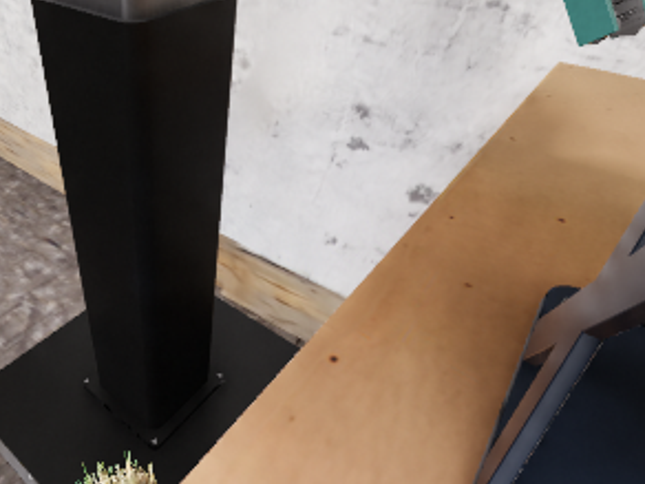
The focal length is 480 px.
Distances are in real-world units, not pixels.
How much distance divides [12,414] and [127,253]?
420 mm

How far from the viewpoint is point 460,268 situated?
15.26 inches

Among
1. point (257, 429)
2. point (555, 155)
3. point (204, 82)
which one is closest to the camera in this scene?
point (257, 429)

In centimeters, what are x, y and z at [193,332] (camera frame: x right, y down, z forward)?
(-18.7, 12.7, 64.3)

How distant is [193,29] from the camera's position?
388 millimetres

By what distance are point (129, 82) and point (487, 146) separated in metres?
0.36

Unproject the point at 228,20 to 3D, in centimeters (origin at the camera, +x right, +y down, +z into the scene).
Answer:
(-9.0, -19.8, 42.6)

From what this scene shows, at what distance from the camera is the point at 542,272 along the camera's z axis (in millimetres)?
402

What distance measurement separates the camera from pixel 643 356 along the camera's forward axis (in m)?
0.34

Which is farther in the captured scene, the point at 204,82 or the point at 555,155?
the point at 555,155

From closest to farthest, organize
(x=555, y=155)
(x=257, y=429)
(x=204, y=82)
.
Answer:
(x=257, y=429) → (x=204, y=82) → (x=555, y=155)

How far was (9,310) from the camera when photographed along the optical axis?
3.971ft

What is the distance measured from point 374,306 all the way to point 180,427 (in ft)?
1.70

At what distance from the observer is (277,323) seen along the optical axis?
1424mm

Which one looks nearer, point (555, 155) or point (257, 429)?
point (257, 429)

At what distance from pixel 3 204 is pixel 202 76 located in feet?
5.23

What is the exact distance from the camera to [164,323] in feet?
1.83

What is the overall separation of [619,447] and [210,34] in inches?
15.34

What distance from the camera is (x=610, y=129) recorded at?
62.9 centimetres

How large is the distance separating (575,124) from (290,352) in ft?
1.72

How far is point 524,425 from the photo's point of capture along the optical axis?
22.9 centimetres

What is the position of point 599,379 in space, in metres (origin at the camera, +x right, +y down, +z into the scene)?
(0.141, 0.077, 0.323)
